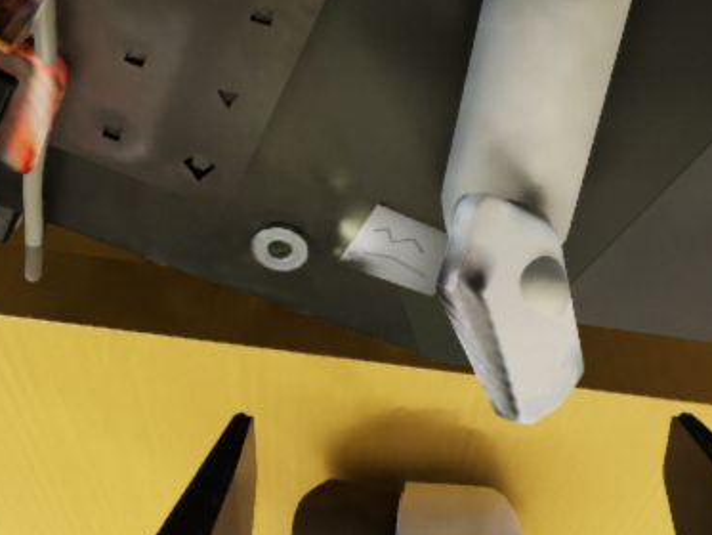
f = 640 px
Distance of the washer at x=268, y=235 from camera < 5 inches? No
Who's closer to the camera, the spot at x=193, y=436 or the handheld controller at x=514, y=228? The handheld controller at x=514, y=228
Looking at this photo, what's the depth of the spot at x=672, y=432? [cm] 9.9 centimeters
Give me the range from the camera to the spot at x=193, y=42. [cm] 16.2 centimeters
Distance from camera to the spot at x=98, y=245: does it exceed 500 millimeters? No
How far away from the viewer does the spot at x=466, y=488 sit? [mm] 310 millimeters
